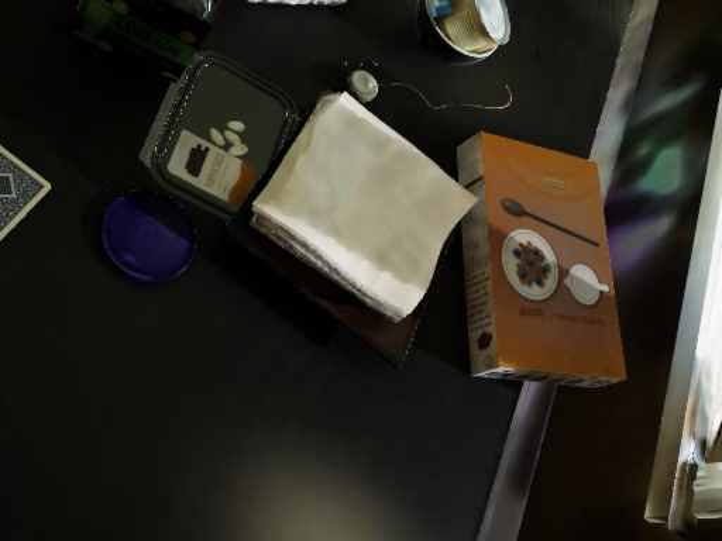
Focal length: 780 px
- What depth does the camera see the small rounded disc at (356,86) at?
- 87.9 centimetres
- Of the two, the orange box at (567,326) and the blue lid at (147,231), which one is farther back?
- the orange box
- How far away from the viewer does the bowl at (443,45) sit?
- 92.3 centimetres
